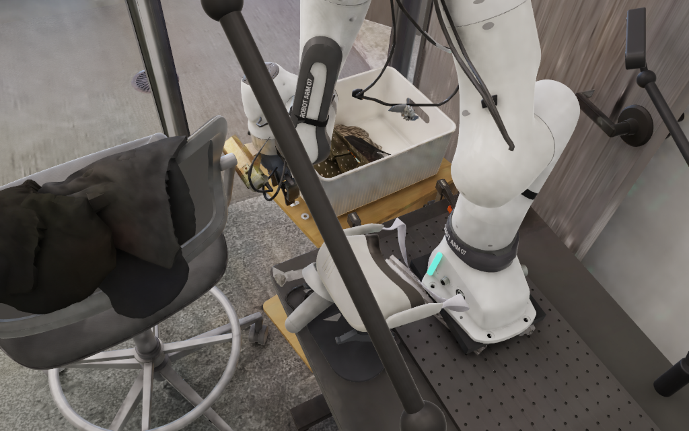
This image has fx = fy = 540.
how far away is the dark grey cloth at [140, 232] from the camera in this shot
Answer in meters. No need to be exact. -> 0.7
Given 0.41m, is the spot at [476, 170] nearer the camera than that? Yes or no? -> no
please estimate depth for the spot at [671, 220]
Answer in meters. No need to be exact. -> 1.3
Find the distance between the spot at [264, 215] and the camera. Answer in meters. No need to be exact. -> 2.1
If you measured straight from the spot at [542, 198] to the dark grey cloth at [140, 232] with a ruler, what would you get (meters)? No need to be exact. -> 1.1
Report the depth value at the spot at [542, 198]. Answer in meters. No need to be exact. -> 1.5
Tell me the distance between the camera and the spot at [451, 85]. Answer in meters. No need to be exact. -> 1.8
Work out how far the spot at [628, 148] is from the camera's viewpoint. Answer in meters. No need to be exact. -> 1.2
